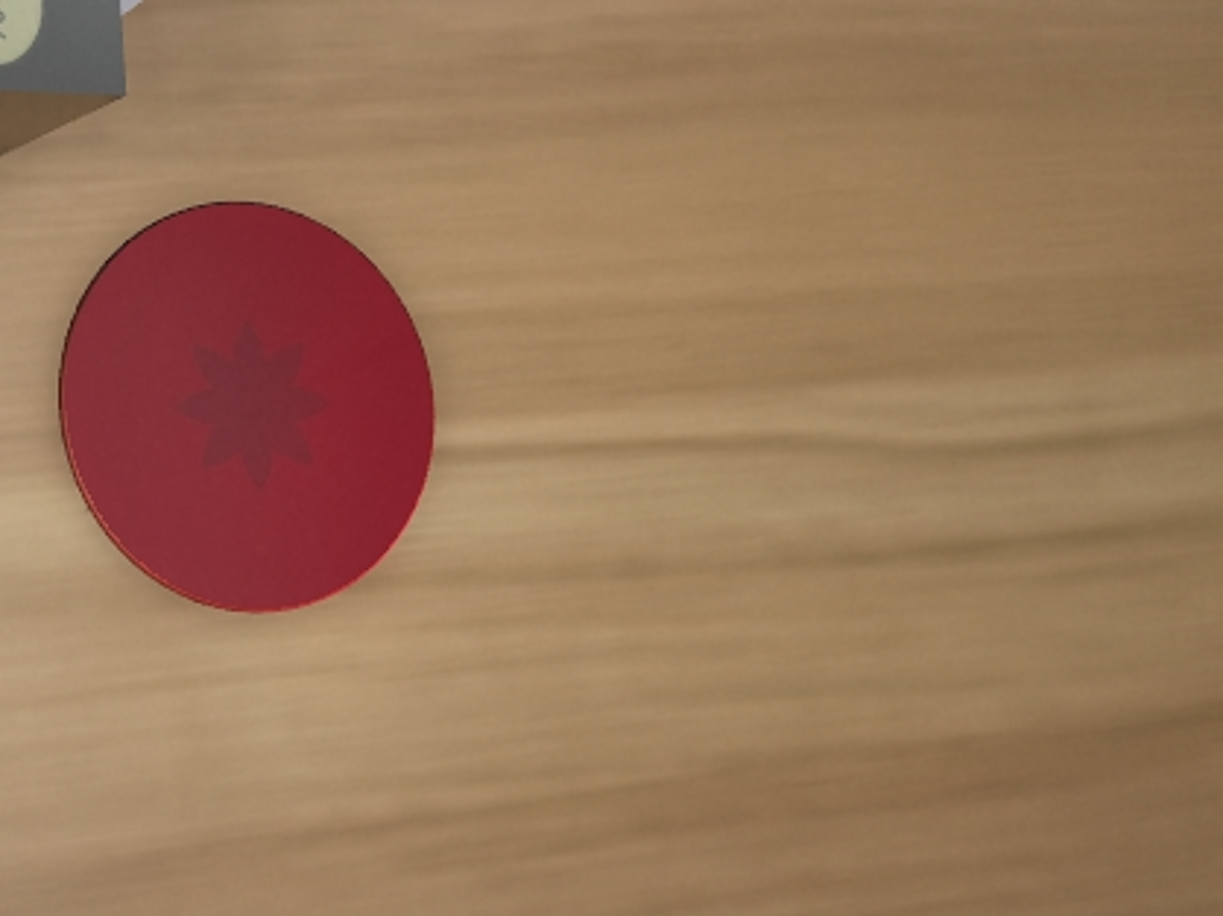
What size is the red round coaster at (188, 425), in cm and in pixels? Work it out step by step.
Actual size ≈ 9.0 cm
Opposite edges: (247, 202), (247, 611)
Size in the image = 611 - 202 = 409 px
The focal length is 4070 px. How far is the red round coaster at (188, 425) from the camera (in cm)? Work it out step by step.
Depth = focal length × actual size / size in the image = 4070 × 9.0 / 409 = 89.6 cm
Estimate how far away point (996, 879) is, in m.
0.967
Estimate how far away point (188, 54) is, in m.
0.895
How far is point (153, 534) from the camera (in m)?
0.875
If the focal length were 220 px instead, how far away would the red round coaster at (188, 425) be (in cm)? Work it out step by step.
Depth = focal length × actual size / size in the image = 220 × 9.0 / 409 = 4.8 cm
